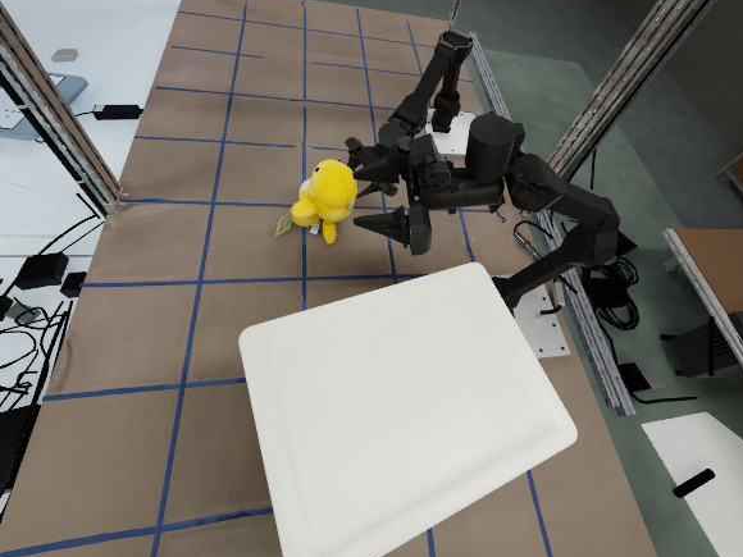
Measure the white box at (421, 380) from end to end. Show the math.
Actual span: about 32.6 cm
Edge pixels: (265, 471), (517, 326)
Apparent span = sqrt((517 - 265)^2 + (471 - 326)^2) = 291 px
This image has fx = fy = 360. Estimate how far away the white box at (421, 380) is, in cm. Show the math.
Depth = focal length * actual span / apparent span = 360 * 32.6 / 291 = 40.3 cm
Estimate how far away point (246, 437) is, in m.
0.729
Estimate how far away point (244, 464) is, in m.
0.705
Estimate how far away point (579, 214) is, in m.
0.577
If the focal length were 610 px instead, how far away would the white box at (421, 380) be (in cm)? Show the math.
Depth = focal length * actual span / apparent span = 610 * 32.6 / 291 = 68.3 cm
